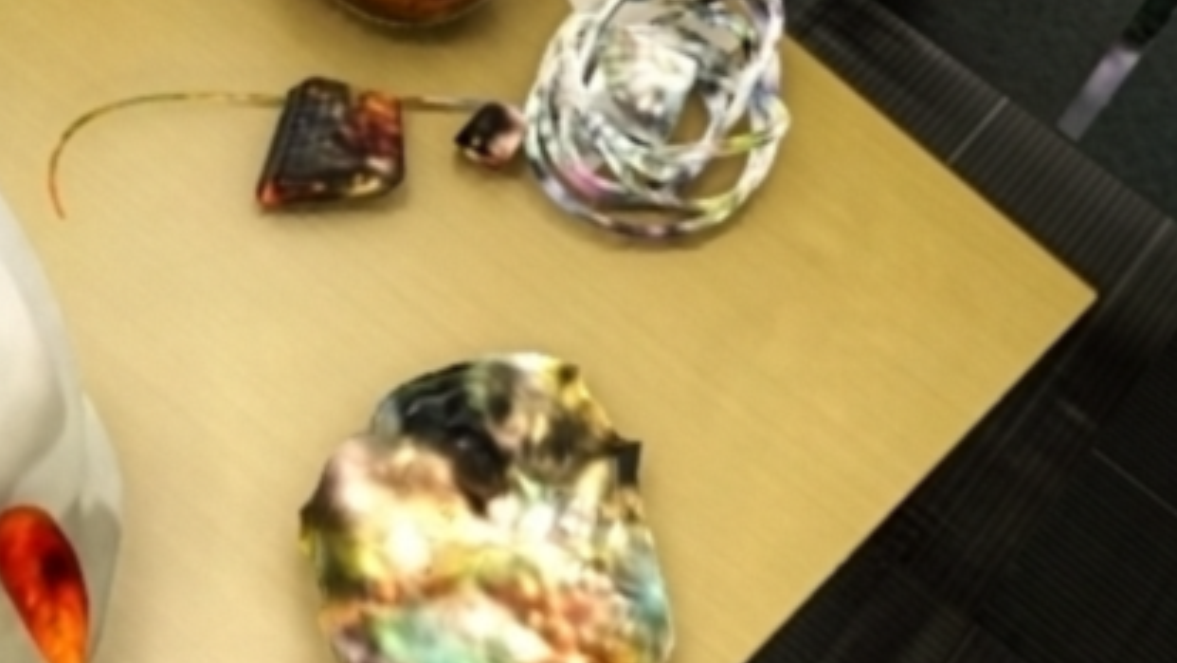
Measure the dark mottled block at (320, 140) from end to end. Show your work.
Actual size ≈ 5.4 cm
Opposite edges: (270, 140), (402, 140)
Apparent size = 402 − 270 = 132 px
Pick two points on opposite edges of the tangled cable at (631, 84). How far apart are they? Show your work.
Actual size ≈ 11.0 cm
Opposite edges: (546, 48), (775, 145)
Apparent size = √((775 − 546)² + (145 − 48)²) = 249 px
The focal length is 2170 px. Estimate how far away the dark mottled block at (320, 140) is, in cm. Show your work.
Depth = focal length × actual size ÷ apparent size = 2170 × 5.4 ÷ 132 = 88.8 cm
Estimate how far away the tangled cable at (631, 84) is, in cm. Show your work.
Depth = focal length × actual size ÷ apparent size = 2170 × 11.0 ÷ 249 = 95.9 cm
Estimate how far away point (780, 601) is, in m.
0.827
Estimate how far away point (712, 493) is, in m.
0.846
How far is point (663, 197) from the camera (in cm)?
91.6
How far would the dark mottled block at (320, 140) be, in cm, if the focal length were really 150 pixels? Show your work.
Depth = focal length × actual size ÷ apparent size = 150 × 5.4 ÷ 132 = 6.1 cm
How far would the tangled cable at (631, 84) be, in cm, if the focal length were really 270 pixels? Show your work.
Depth = focal length × actual size ÷ apparent size = 270 × 11.0 ÷ 249 = 11.9 cm
